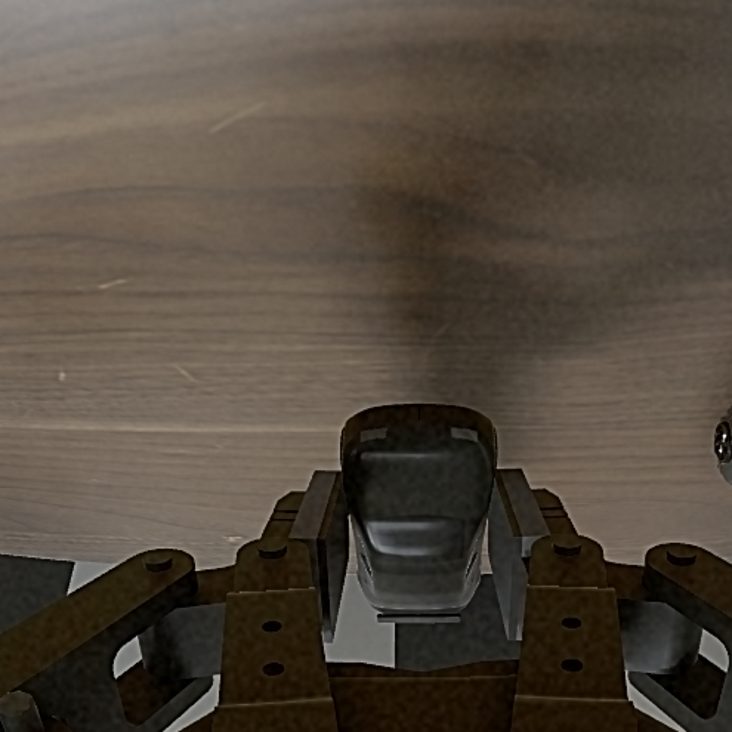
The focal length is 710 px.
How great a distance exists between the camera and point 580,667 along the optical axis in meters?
0.07

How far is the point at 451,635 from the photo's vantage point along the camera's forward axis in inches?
19.39

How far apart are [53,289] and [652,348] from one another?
0.16 meters

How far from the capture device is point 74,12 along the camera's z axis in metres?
0.12

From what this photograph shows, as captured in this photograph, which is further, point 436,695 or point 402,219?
point 402,219

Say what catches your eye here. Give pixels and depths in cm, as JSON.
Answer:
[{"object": "black toy car", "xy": [431, 487], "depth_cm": 14.5}]

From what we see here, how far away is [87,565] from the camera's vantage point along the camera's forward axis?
117.4 centimetres

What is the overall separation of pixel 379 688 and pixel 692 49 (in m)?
0.12

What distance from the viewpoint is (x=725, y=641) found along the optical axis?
85 millimetres

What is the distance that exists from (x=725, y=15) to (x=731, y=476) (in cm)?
14.5

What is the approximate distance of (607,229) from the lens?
151 mm

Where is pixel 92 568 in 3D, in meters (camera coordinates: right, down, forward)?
(-0.494, 0.362, 1.169)

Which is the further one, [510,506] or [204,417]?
[204,417]

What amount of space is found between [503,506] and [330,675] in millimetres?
58

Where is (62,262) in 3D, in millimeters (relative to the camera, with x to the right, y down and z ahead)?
(-76, -26, 165)

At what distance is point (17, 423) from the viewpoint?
22.1 centimetres

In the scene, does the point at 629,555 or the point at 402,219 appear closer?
the point at 402,219

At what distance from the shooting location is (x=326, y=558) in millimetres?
120
